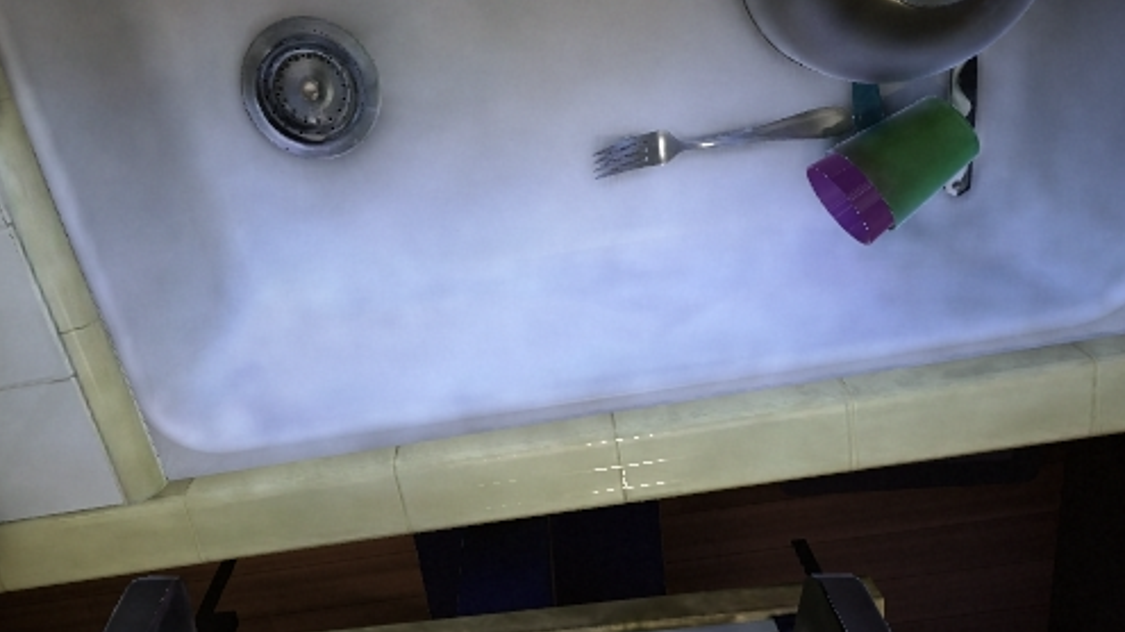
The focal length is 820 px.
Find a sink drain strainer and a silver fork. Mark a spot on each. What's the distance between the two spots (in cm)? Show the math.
Sink drain strainer: at (296, 92), depth ≈ 68.3 cm
Silver fork: at (660, 151), depth ≈ 67.2 cm
Gap across the image ≈ 30.6 cm
Depth gap = 68.3 − 67.2 = 1.1 cm
Total distance = √(gap across the image² + depth gap²) = √(30.6² + 1.1²) = 30.6 cm
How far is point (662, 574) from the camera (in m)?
1.479
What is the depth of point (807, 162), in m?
0.671
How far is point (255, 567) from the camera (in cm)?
178.3
